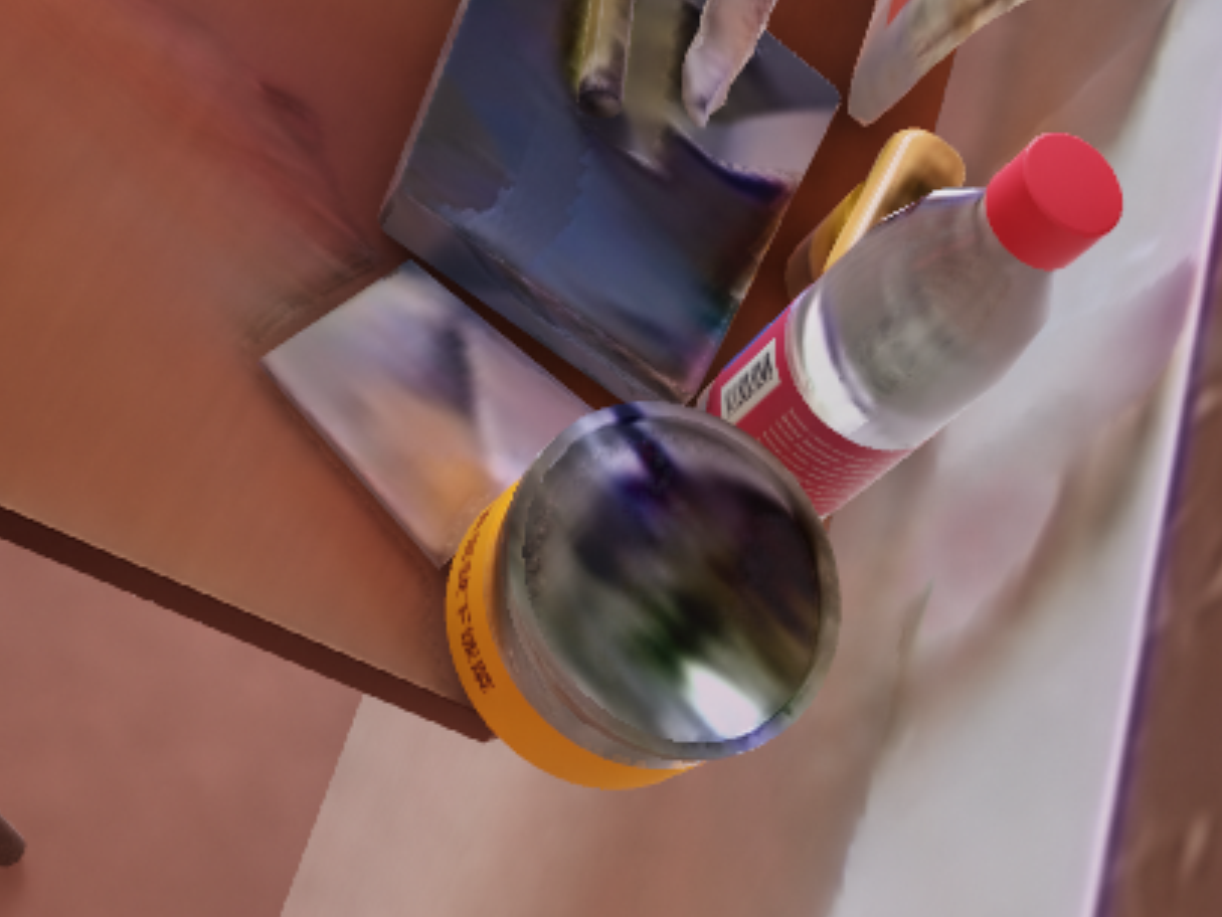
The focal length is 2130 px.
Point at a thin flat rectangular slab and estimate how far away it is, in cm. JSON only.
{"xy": [408, 423], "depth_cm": 61.4}
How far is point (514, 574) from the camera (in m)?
0.549
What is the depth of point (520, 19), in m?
0.661
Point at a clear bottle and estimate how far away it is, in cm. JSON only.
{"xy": [882, 366], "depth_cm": 56.8}
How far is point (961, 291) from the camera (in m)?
0.546
